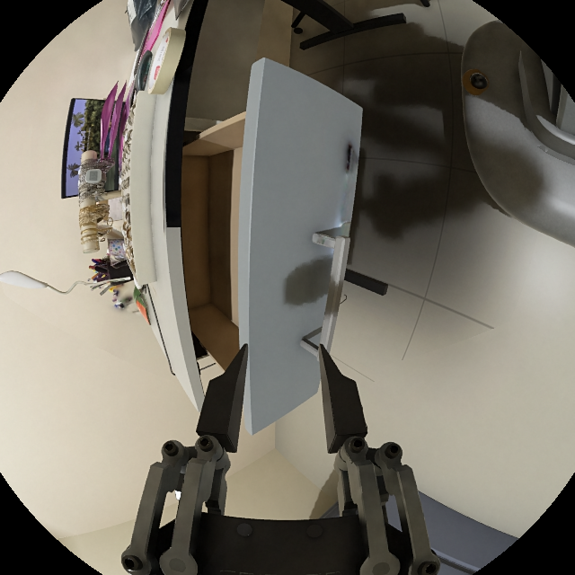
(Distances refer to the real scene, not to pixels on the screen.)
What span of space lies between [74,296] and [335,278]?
91.2 centimetres

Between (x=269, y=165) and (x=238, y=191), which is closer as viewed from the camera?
(x=269, y=165)

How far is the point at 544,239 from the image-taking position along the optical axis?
0.369 m

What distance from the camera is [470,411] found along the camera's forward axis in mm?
616

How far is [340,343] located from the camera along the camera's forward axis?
1.059m

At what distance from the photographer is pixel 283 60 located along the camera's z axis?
0.808 meters

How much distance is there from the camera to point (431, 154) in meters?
0.572

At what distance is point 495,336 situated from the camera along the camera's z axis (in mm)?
537

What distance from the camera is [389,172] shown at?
704 mm

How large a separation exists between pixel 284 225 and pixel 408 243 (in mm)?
704

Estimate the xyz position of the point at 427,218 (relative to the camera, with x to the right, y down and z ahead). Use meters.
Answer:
(0.455, -0.224, 0.652)

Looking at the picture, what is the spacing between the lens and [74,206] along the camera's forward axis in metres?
0.523

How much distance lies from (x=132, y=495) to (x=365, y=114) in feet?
8.364

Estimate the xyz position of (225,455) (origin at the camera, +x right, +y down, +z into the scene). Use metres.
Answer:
(-0.024, 0.064, 0.071)

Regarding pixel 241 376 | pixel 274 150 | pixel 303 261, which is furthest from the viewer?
pixel 303 261

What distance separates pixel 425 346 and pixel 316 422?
94.3 centimetres

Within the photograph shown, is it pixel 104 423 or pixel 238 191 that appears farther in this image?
pixel 104 423
